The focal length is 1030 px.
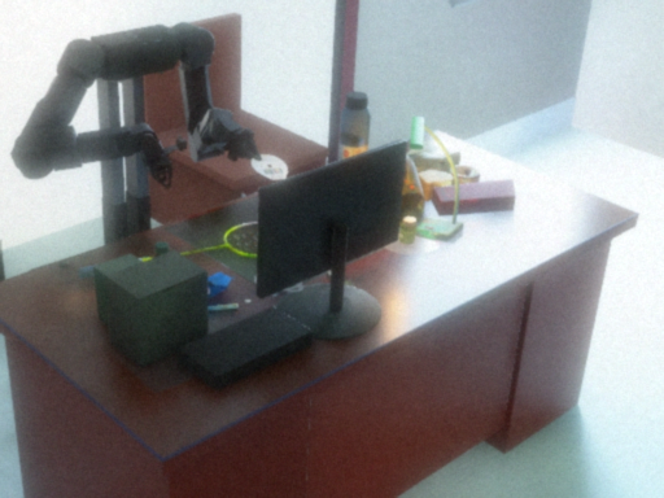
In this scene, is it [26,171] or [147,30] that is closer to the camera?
[26,171]

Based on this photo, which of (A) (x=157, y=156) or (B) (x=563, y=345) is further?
(B) (x=563, y=345)

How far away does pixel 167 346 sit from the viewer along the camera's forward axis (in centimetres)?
245.8

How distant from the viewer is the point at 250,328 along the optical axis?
2.521 metres

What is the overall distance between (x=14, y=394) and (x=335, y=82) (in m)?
2.133

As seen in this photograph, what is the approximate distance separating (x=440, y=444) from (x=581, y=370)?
2.382 ft

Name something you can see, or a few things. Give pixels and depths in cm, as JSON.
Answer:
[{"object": "dark box", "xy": [148, 305], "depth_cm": 236.0}, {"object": "thin flat disc", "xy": [272, 171], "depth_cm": 318.8}, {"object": "flat black box", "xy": [285, 339], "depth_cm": 249.0}, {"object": "gum jar", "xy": [405, 231], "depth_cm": 299.9}, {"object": "maroon box", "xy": [470, 201], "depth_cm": 319.8}, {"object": "monitor", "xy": [296, 241], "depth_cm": 247.3}]

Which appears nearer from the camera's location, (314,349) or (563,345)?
(314,349)

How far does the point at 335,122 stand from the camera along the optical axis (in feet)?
14.691

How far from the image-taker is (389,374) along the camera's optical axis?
2757 millimetres

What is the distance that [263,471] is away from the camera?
2.495 m

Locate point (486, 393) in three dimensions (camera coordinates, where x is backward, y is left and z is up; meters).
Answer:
(-3.186, -0.478, -0.446)

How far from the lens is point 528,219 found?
10.527ft

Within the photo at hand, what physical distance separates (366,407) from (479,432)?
25.61 inches

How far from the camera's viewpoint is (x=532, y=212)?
3.258 meters

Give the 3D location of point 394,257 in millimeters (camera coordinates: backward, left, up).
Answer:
(-2955, -180, -24)

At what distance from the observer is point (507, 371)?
3.226m

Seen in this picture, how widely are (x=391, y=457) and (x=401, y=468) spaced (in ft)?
0.291
